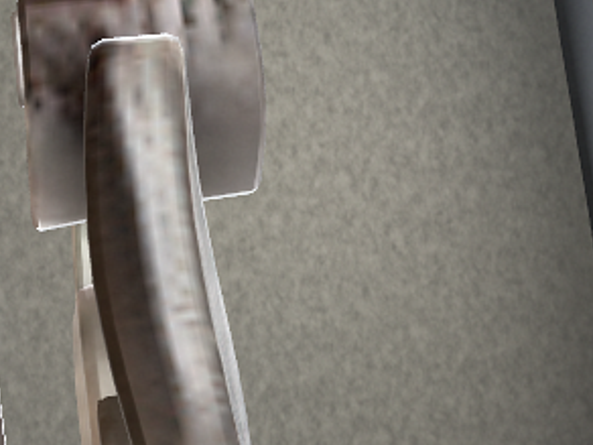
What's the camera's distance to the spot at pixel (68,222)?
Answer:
Approximately 190 mm
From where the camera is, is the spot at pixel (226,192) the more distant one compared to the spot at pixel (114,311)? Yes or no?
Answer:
Yes
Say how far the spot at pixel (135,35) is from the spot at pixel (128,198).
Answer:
Approximately 23 mm
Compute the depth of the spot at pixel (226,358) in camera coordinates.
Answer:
Approximately 167 mm
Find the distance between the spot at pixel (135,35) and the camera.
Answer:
Approximately 179 mm
